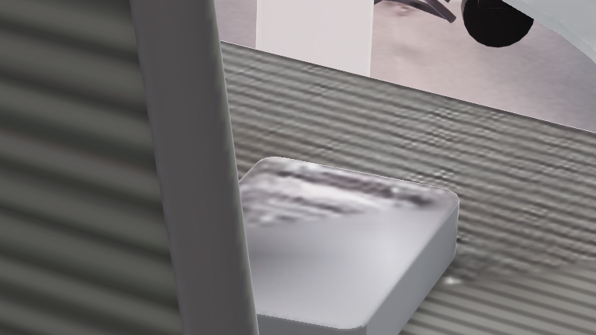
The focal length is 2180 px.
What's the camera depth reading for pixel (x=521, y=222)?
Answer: 1055 millimetres
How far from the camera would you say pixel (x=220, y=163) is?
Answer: 475 millimetres
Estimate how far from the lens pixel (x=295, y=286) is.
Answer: 928 millimetres
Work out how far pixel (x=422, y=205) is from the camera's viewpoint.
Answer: 1000 millimetres
